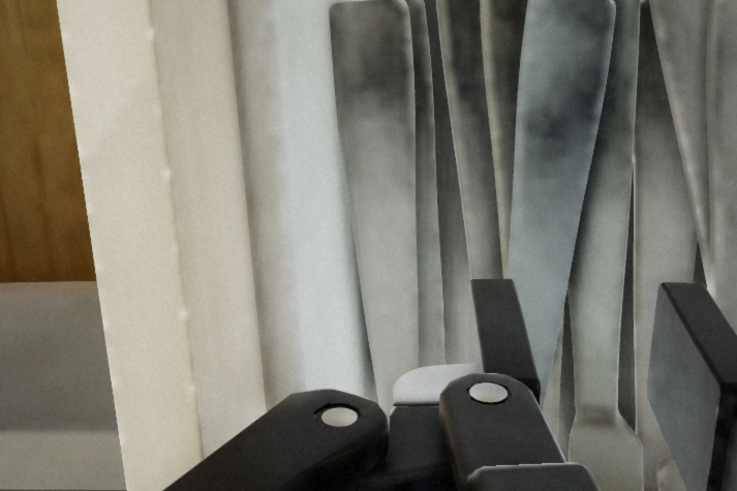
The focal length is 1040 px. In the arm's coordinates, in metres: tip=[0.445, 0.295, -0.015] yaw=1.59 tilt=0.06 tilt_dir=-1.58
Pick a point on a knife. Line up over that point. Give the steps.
Knife: pixel (556, 158)
Where the gripper would land: (557, 230)
Offset right in the picture ≈ -0.002 m
Offset up in the picture ≈ 0.015 m
Picture right, in the arm's axes = (cos(yaw), sin(yaw)) = (cos(1.59), sin(1.59)) = (-0.019, 1.000)
Picture up, in the arm's axes = (-sin(yaw), cos(yaw)) = (-1.000, -0.019)
Move = offset right · picture right + offset up · picture up = -0.002 · (-0.019, 1.000) + 0.015 · (-1.000, -0.019) = (-0.015, -0.002) m
Goal = tip + move = (0.445, 0.295) + (-0.015, -0.002) = (0.430, 0.293) m
Distance to move = √((-0.015)² + (-0.002)²) = 0.015 m
Lined up before moving (within 0.02 m)? 0.015 < 0.02, so yes
